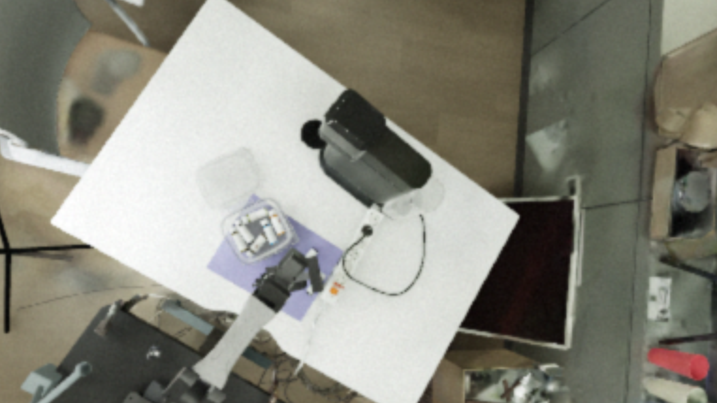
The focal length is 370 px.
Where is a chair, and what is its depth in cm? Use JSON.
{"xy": [15, 6], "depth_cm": 99.1}
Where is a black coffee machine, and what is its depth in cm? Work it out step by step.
Location: (375, 174)
Edge pixels: (324, 115), (404, 194)
Span in pixels = sqrt((404 - 324)**2 + (194 - 115)**2) = 112 px
Physical span ~ 28.4 cm
Distance from the camera = focal length * physical span / span in pixels = 370 * 28.4 / 112 = 93.8 cm
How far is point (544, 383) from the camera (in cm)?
155.0
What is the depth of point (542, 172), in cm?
192.2
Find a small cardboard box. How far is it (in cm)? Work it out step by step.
Location: (695, 215)
Edge pixels: (681, 147), (686, 261)
Span in pixels = sqrt((686 - 681)**2 + (261 - 147)**2) = 114 px
Physical span ~ 39.9 cm
Distance from the camera = focal length * physical span / span in pixels = 370 * 39.9 / 114 = 129.5 cm
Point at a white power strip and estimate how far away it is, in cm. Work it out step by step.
Location: (330, 294)
Edge pixels: (322, 310), (376, 211)
Span in pixels = sqrt((376 - 322)**2 + (310 - 211)**2) = 113 px
Physical span ~ 35.3 cm
Distance from the camera = focal length * physical span / span in pixels = 370 * 35.3 / 113 = 115.6 cm
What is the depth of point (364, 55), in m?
1.946
